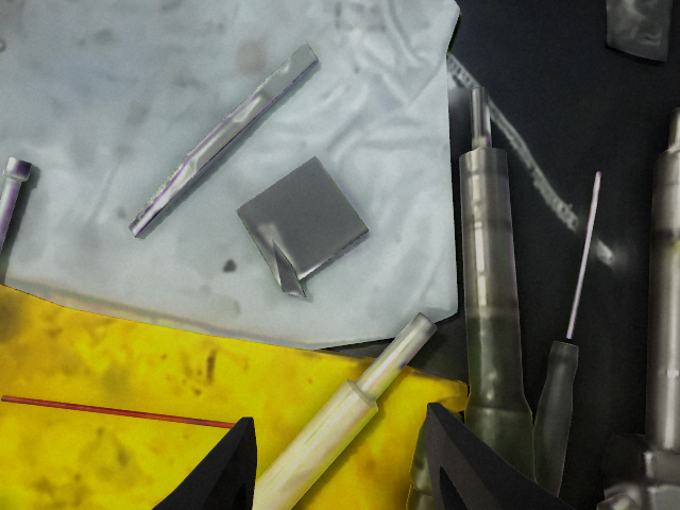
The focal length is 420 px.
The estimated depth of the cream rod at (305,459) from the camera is 16.2 centimetres.
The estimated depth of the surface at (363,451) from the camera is 17.6 centimetres.
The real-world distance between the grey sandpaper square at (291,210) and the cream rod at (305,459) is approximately 9.8 centimetres.
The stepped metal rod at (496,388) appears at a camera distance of 16.2 centimetres.
